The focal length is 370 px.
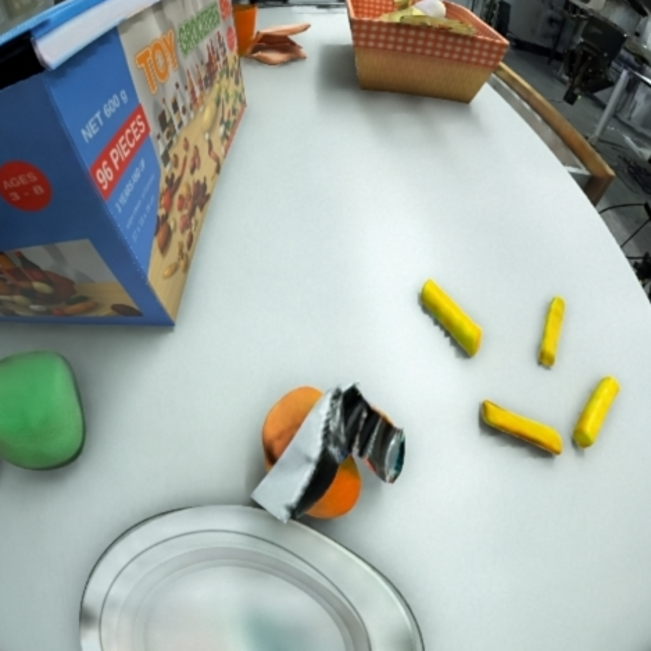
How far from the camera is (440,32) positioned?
28.9 centimetres

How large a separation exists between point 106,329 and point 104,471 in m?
0.091

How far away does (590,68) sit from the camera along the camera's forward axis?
0.392 metres

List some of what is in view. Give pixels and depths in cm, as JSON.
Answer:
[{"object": "checkered container", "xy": [429, 49], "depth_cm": 31.2}, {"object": "orange toy fruit", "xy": [315, 486], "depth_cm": 11.6}, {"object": "green rounded toy", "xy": [36, 426], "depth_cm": 13.3}, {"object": "blue play food box", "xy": [6, 179], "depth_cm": 10.3}]

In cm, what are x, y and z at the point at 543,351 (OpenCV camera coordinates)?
(13.5, 1.6, 20.0)

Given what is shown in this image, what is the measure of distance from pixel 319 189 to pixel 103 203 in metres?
0.182

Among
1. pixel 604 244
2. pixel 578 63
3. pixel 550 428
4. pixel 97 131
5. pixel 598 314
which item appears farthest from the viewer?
pixel 578 63

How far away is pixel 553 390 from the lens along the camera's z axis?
0.642 feet

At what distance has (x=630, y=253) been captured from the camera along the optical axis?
4.989 feet

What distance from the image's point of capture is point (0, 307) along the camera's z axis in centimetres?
18.7

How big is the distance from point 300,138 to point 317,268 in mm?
162

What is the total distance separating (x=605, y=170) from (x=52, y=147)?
2.090 feet

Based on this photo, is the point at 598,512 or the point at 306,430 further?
the point at 598,512

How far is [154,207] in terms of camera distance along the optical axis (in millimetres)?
171

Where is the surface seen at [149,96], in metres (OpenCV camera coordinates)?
(-0.089, -0.118, 0.147)

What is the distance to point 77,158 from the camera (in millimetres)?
104

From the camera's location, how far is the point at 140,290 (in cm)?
17.8

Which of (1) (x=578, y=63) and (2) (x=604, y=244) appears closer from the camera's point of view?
(2) (x=604, y=244)
